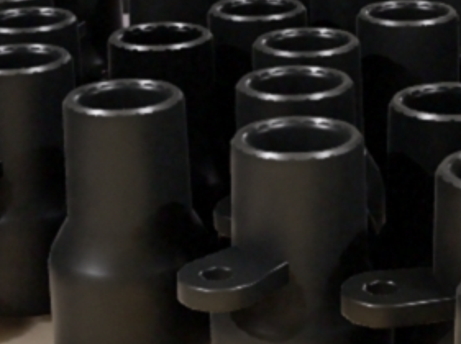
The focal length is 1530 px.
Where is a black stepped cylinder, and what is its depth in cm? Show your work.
Location: (125, 282)
Edges: (59, 230), (206, 230)
Span in pixels = 206 - 59 = 147 px
Physical span: about 2.3 cm
Depth = focal length * physical span / span in pixels = 1530 * 2.3 / 147 = 23.9 cm
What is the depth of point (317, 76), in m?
0.24
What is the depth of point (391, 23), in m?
0.27
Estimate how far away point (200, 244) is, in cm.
23.6
